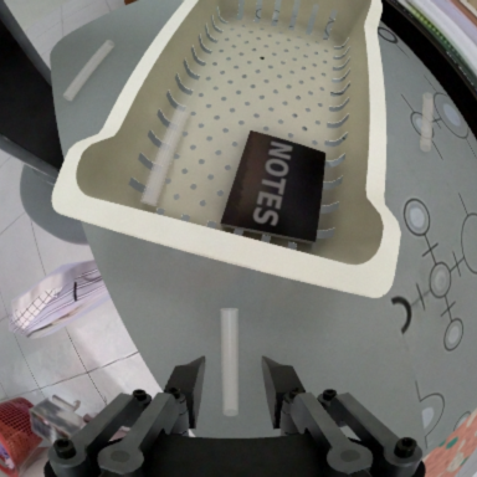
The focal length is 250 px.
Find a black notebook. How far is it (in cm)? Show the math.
Position in the image: (270, 195)
Opposite edges: (234, 178), (321, 195)
Apparent size = √((321 − 234)² + (195 − 178)²) = 89 px
True size ≈ 6.6 cm
Distance from the camera = focal length × true size ÷ apparent size = 250 × 6.6 ÷ 89 = 18.5 cm
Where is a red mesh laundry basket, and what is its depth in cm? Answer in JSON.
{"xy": [19, 409], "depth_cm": 70.1}
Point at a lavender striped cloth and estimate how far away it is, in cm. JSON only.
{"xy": [68, 296], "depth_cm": 65.5}
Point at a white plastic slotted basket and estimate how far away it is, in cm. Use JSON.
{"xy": [374, 260], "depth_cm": 10.5}
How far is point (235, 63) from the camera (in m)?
0.205
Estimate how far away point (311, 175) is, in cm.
17.7
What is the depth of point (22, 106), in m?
0.326
